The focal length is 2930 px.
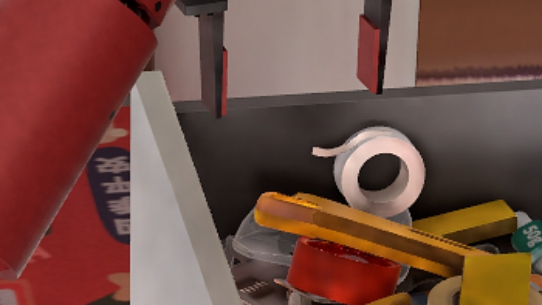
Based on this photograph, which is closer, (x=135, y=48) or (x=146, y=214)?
(x=135, y=48)

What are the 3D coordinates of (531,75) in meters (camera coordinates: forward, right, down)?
(2.033, 0.181, -0.054)

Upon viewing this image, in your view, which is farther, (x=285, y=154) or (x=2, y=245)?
(x=285, y=154)

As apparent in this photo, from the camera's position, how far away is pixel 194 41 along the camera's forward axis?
3.667 metres

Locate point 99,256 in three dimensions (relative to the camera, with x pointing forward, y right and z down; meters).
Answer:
(3.620, -0.211, 0.128)

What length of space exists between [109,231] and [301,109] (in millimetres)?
1791

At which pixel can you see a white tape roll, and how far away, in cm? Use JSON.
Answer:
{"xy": [401, 188], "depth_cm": 192.1}

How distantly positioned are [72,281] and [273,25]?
0.570 metres

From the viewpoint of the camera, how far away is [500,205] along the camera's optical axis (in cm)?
195.1

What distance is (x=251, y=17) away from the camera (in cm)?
326.4

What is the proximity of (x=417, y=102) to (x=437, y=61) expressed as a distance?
0.409m

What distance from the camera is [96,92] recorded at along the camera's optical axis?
1265mm

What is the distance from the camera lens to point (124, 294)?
11.605 feet

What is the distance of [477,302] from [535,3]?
1.021 ft

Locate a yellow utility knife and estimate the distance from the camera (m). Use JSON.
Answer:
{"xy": [446, 263], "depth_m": 1.845}

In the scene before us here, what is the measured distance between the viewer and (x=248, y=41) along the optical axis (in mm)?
3292

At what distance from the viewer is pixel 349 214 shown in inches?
73.58

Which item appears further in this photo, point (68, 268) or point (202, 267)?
point (68, 268)

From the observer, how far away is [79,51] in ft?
4.128
